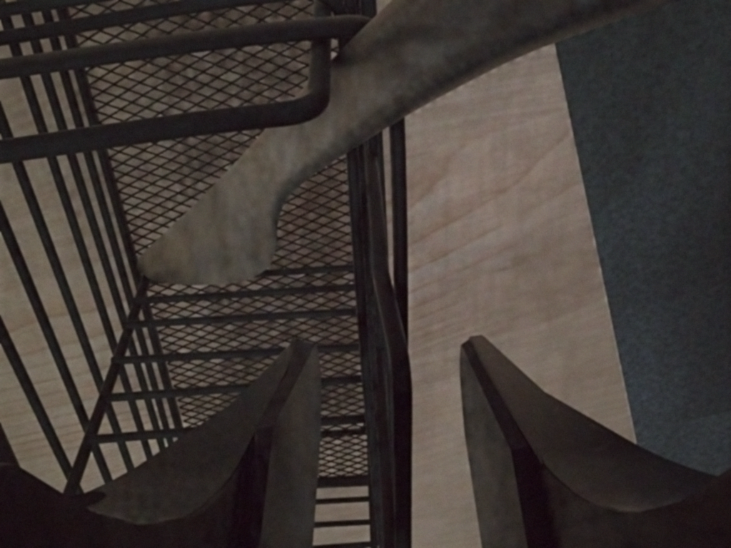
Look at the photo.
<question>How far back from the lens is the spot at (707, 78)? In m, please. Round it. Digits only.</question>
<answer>0.88</answer>
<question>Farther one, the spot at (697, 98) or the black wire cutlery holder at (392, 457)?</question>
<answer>spot at (697, 98)</answer>
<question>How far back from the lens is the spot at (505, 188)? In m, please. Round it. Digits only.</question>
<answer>0.26</answer>
